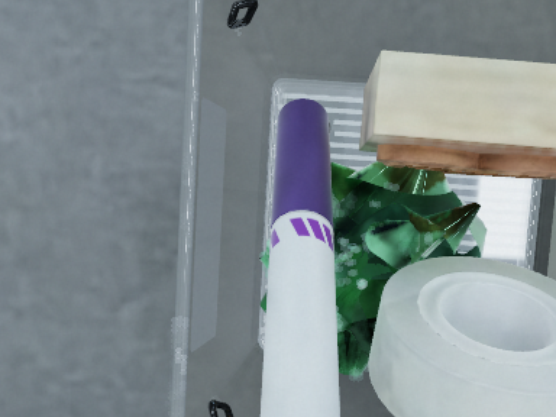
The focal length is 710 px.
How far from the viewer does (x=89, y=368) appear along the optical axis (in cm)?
21.2

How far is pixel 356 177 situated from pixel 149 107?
0.066m

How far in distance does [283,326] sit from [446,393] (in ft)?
0.120

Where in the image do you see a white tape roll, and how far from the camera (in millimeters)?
[474,397], 134 millimeters

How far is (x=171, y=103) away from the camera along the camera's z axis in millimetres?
210

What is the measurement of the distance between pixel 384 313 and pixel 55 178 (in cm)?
11.1

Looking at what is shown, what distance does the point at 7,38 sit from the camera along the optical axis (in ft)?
0.695

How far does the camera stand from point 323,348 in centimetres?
12.7

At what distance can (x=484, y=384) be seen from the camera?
133 mm

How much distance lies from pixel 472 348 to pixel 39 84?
0.472ft

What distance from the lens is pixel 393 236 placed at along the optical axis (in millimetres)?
170

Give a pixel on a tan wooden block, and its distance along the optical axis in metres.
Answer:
(416, 113), 0.153 metres

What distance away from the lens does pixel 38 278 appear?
0.212 m

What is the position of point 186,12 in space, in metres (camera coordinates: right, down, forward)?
(-0.026, -0.055, 0.210)

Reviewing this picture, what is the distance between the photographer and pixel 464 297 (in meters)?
0.167

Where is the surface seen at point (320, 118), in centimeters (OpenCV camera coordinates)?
(1.1, -2.3, 18.5)
